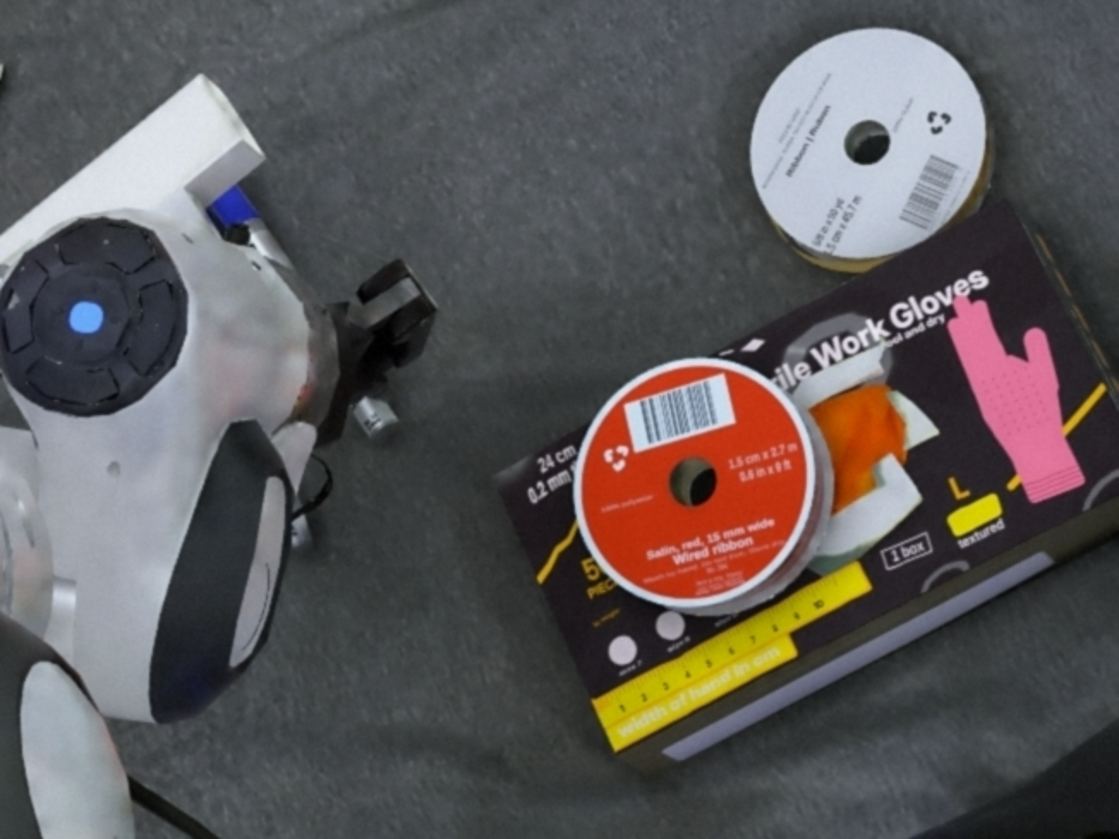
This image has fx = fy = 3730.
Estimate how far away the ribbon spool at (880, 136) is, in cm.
154.1
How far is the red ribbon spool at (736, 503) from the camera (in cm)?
148.3
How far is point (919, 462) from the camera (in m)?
1.470
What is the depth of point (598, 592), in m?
1.507
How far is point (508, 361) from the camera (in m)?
1.604
